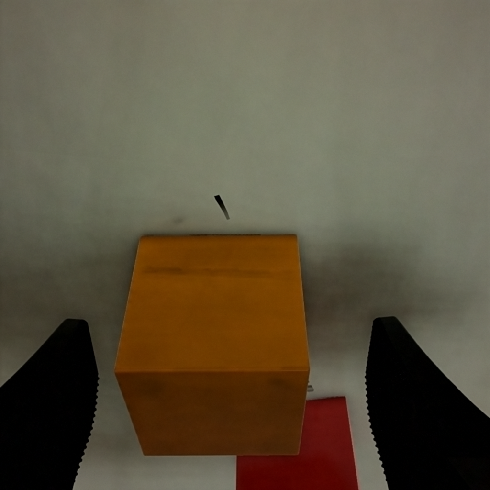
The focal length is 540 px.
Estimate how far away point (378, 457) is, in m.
0.231
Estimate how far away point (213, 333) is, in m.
0.117
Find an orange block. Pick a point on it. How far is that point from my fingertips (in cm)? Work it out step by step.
Where the fingertips would meet: pixel (230, 344), depth ≈ 14.6 cm
Orange block: pixel (227, 366), depth ≈ 11.1 cm
Ahead = object depth − fingertip depth = 11.1 − 14.6 = -3.5 cm
Right of the fingertips ≈ 0.0 cm
Down from the fingertips ≈ -0.2 cm
Distance = √(ahead² + right² + down²) = √((-3.5)² + 0.0² + (-0.2)²) = 3.5 cm
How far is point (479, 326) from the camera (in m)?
0.166
